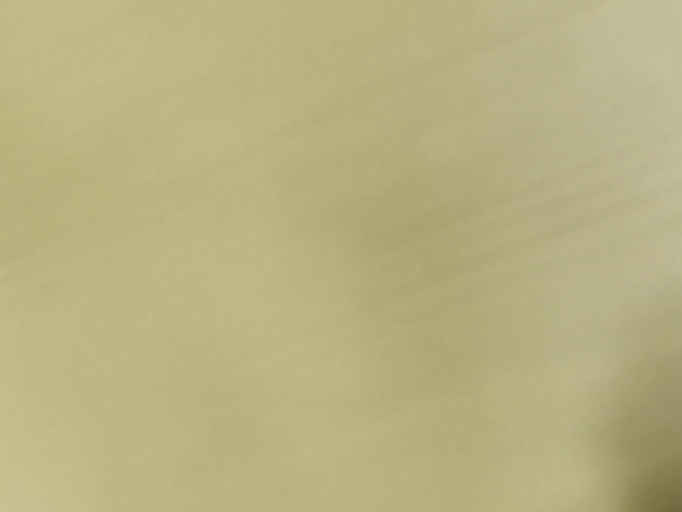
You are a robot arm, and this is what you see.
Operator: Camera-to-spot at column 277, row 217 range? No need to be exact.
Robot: It's about 25 centimeters away.
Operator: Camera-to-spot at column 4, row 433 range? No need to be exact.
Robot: It's about 27 centimeters away.
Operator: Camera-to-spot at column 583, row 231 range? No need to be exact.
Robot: It's about 24 centimeters away.
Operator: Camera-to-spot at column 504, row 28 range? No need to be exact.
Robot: It's about 24 centimeters away.
